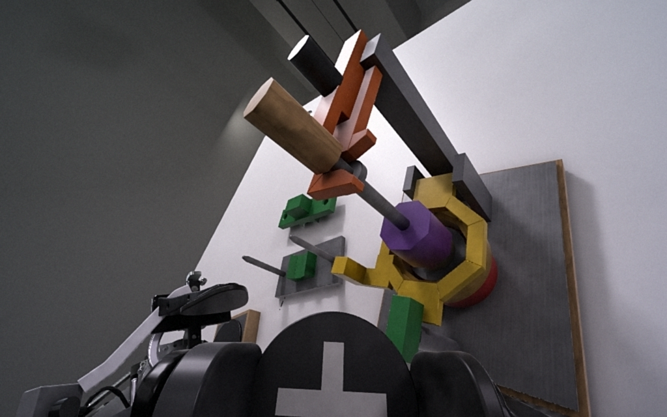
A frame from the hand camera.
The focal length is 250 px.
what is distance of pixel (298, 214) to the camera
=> I'd estimate 43.9 cm.
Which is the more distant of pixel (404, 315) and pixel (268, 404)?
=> I'd go with pixel (404, 315).
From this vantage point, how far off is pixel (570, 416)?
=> Roughly 14.7 cm from the viewpoint.
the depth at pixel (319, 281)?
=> Pixel (319, 281) sits about 35.4 cm away.
